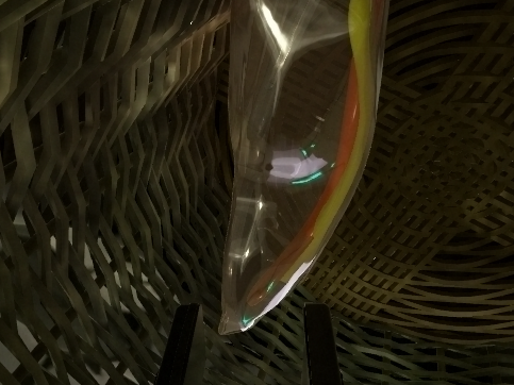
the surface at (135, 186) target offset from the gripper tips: 36 mm to the left, 29 mm up, 27 mm forward
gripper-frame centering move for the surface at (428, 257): 65 mm to the right, 14 mm down
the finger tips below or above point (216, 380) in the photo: above
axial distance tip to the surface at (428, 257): 51 mm
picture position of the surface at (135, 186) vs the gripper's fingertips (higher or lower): higher
